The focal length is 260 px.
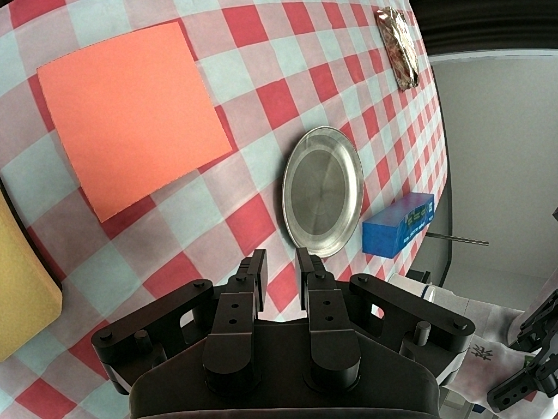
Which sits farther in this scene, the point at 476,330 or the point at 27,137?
the point at 476,330

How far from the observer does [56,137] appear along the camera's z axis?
112mm

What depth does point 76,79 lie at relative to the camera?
7.0cm

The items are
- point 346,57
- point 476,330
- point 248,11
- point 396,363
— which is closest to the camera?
point 396,363

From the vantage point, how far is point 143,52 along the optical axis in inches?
3.42

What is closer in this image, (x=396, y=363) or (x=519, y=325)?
(x=396, y=363)

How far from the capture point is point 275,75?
21.9 cm

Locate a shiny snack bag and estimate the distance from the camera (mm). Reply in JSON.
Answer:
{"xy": [390, 33], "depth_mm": 342}

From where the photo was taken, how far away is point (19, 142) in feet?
0.309

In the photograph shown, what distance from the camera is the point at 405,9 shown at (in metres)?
0.450

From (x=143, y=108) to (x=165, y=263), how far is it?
0.115 metres

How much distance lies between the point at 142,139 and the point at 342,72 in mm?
277

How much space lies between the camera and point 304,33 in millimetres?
238

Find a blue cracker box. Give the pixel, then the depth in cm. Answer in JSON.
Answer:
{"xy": [376, 235], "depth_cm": 33.1}

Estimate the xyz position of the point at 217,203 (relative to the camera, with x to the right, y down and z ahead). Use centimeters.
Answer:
(-4.8, -0.4, 19.5)

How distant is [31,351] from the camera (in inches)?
3.88

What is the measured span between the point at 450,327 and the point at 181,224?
0.559 ft

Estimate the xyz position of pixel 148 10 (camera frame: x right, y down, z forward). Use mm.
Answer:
(-96, -146, 133)

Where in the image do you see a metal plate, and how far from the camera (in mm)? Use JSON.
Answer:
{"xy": [323, 186], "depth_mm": 278}

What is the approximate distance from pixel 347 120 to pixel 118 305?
0.306m
